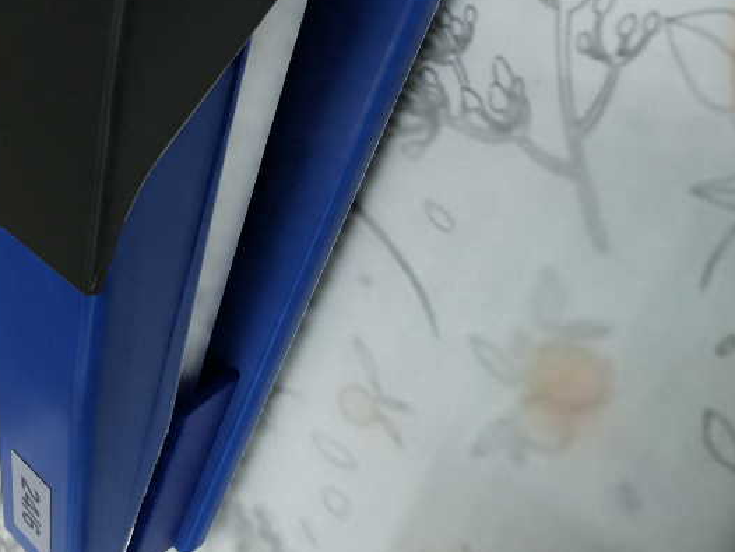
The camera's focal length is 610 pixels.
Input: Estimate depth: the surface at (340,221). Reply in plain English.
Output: In this image, the depth of the surface at (340,221) is roughly 4.5 in.
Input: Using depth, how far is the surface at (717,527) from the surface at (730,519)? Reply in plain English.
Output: The segment joining the surface at (717,527) and the surface at (730,519) has a length of 0.1 in.
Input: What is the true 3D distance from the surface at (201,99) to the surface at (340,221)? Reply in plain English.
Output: The actual distance between the surface at (201,99) and the surface at (340,221) is close to 1.6 in.
